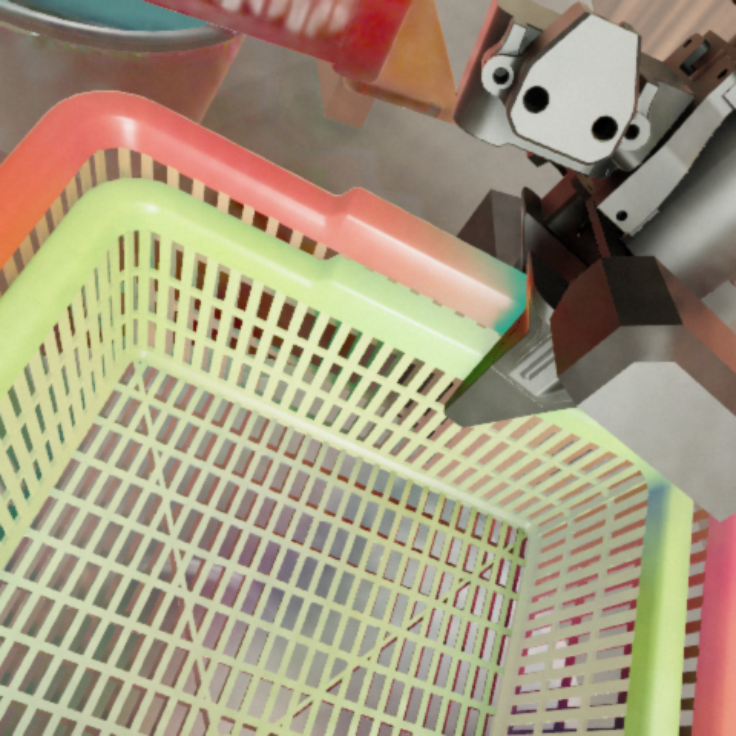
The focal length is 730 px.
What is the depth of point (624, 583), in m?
0.278
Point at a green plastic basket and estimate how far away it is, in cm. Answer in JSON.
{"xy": [17, 324], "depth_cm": 20.2}
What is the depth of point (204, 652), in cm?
25.7
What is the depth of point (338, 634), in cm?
27.7
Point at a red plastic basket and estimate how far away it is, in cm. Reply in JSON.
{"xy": [454, 279], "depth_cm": 24.9}
